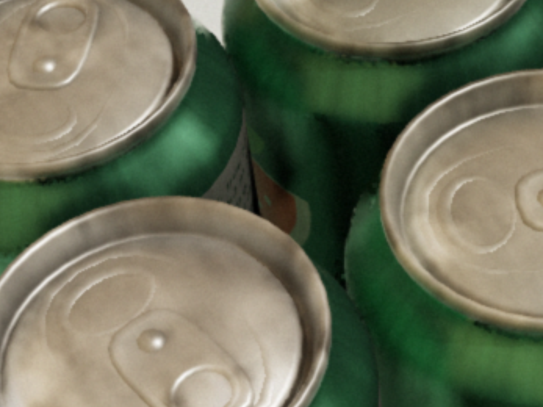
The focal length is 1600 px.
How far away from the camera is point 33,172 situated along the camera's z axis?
26.3cm

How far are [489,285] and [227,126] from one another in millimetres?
62

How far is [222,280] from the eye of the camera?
9.74 inches

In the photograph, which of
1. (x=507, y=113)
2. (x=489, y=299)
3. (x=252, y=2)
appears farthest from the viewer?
(x=252, y=2)

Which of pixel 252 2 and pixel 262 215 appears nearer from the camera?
pixel 252 2

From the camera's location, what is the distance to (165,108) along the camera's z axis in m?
0.269

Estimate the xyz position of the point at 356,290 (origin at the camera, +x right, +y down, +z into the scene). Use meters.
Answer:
(0.013, 0.014, 0.256)

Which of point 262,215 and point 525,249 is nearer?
point 525,249

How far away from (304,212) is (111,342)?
2.91 inches

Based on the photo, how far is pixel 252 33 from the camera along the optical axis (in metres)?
0.291

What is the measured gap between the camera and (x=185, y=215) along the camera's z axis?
0.838ft

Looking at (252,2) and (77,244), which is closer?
(77,244)

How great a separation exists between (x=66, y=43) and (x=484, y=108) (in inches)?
2.96

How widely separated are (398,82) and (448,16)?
0.053 ft

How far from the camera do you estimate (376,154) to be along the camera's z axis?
0.284 m

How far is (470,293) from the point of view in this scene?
0.794 ft

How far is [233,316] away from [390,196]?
0.105 ft

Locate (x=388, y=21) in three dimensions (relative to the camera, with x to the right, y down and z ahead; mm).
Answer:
(21, -32, 283)

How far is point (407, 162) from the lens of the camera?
0.261 metres

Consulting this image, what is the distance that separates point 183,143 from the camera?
27.4 cm

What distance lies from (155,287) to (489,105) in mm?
65

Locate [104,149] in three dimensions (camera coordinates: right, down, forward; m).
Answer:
(-0.027, -0.009, 0.264)

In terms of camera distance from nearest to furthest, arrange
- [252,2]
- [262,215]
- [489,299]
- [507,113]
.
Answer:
1. [489,299]
2. [507,113]
3. [252,2]
4. [262,215]
